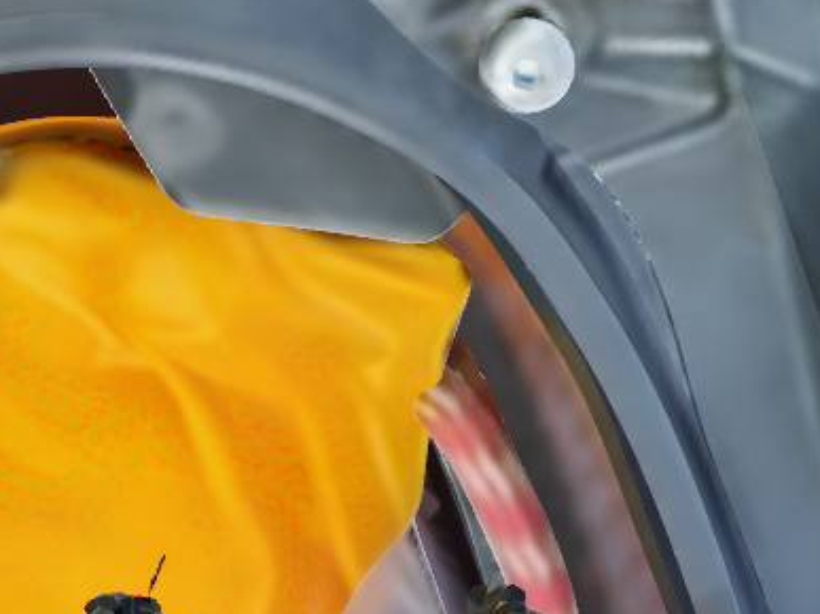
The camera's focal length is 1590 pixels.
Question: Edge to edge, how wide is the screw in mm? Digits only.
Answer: 11

